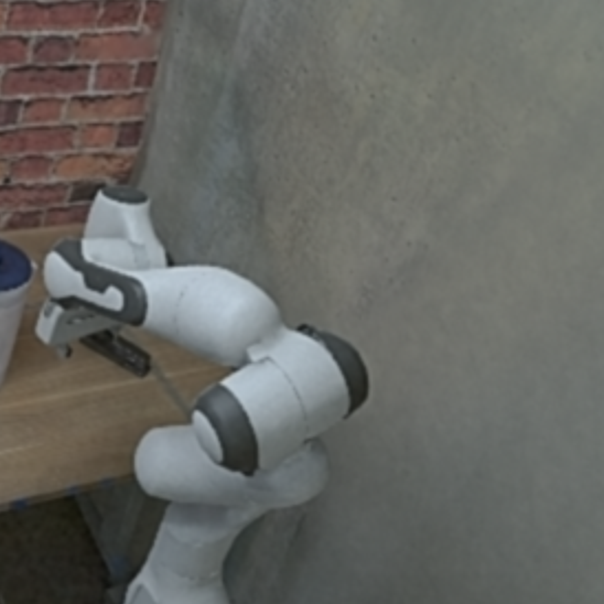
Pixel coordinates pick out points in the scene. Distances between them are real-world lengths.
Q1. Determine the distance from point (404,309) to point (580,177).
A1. Approximately 1.4 ft.

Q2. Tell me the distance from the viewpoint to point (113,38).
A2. Approximately 7.9 ft.

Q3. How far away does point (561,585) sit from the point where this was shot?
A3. Approximately 6.0 ft.

